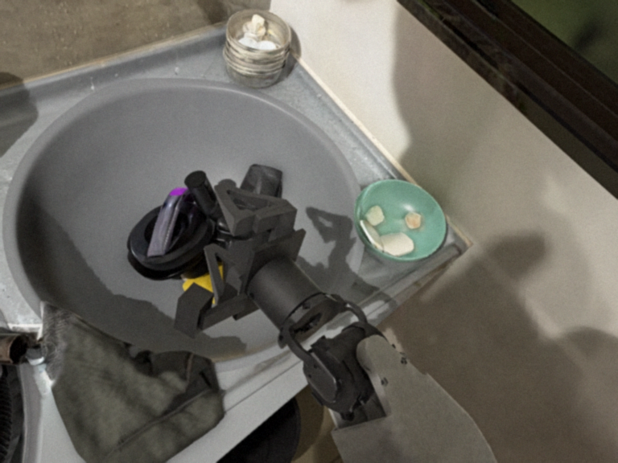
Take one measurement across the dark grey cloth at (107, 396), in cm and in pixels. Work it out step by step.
Actual size ≈ 19.7 cm
Opposite edges: (47, 375), (208, 431)
Size in pixels = √((208 − 47)² + (431 − 375)²) = 170 px
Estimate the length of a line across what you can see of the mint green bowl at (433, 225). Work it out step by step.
Actual size ≈ 13.8 cm
Opposite edges: (353, 221), (445, 221)
Size in pixels = 445 − 353 = 92 px
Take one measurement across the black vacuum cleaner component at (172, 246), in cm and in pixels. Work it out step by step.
Actual size ≈ 14.3 cm
Opposite edges: (142, 275), (206, 215)
Size in pixels = √((206 − 142)² + (275 − 215)²) = 88 px
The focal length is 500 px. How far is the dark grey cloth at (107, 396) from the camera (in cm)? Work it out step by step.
Distance from the camera = focal length × actual size ÷ size in pixels = 500 × 19.7 ÷ 170 = 57.9 cm
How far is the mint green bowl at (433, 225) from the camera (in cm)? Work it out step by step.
Distance from the camera = focal length × actual size ÷ size in pixels = 500 × 13.8 ÷ 92 = 75.0 cm
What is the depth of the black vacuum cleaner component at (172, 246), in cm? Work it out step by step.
Distance from the camera = focal length × actual size ÷ size in pixels = 500 × 14.3 ÷ 88 = 81.2 cm
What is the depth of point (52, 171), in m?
0.762
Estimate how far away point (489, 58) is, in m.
0.607
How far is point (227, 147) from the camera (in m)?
0.937
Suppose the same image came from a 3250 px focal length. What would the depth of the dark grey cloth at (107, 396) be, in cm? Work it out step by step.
Distance from the camera = focal length × actual size ÷ size in pixels = 3250 × 19.7 ÷ 170 = 376.6 cm
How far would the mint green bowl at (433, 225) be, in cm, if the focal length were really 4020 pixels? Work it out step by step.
Distance from the camera = focal length × actual size ÷ size in pixels = 4020 × 13.8 ÷ 92 = 603.0 cm
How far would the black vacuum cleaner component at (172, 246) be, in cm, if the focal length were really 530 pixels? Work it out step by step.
Distance from the camera = focal length × actual size ÷ size in pixels = 530 × 14.3 ÷ 88 = 86.1 cm
